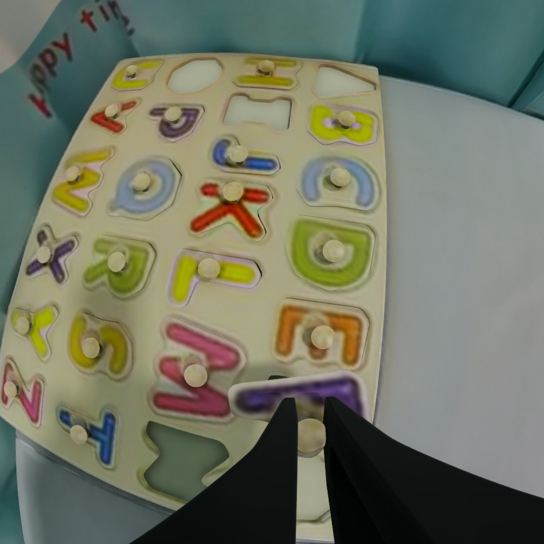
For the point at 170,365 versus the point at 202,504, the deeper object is the point at 170,365.
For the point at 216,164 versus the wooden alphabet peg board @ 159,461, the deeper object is the point at 216,164.
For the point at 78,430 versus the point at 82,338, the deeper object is the point at 82,338.
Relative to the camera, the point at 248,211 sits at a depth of 15.5 centimeters.
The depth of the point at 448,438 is 12.4 centimeters.
